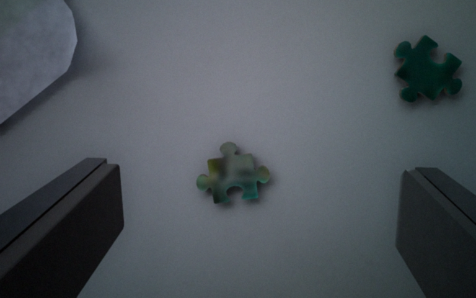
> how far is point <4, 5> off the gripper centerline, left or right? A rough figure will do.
left 7 cm
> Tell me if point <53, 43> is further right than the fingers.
nope
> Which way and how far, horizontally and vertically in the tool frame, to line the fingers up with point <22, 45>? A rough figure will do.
left 7 cm / up 3 cm
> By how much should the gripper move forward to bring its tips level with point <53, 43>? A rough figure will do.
around 4 cm
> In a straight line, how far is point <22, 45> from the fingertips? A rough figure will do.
around 8 cm
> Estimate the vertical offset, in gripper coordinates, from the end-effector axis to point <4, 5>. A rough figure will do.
up 4 cm
